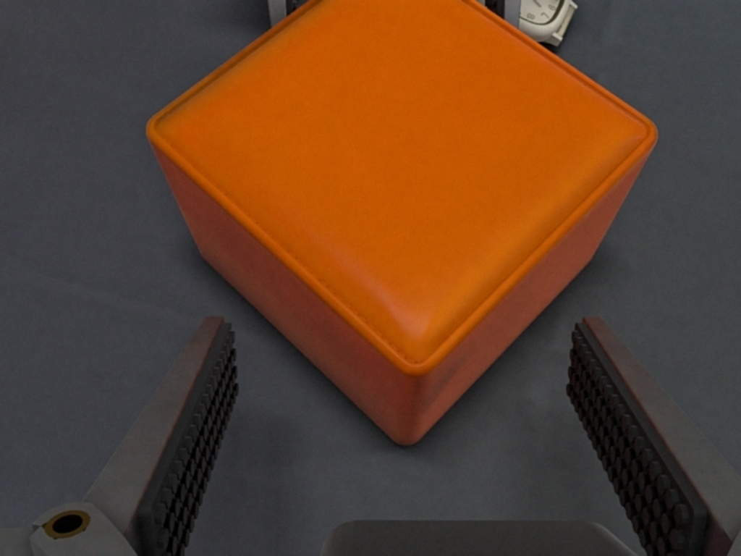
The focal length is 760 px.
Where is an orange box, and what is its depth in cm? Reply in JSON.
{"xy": [468, 135], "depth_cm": 19.7}
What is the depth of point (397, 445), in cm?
24.0
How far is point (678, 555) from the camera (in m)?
0.12
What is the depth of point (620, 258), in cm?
26.7
